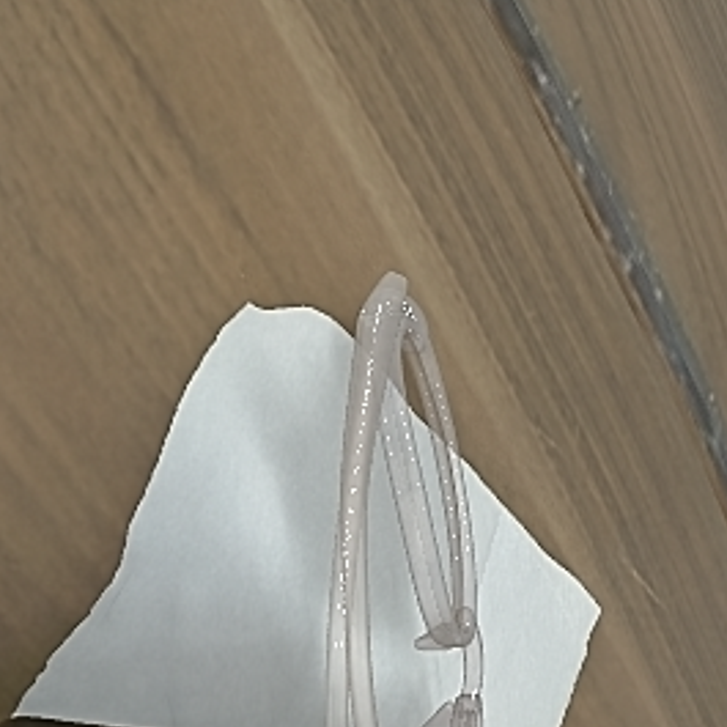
closer to camera: the spot at 42,174 or the spot at 470,363?
The spot at 42,174.
Let me know the depth of the clear glasses at 418,415. (Unit: centimetres)
Around 14.1cm.
depth from camera for the spot at 272,711
(Unit: centimetres)
Around 17.4cm.
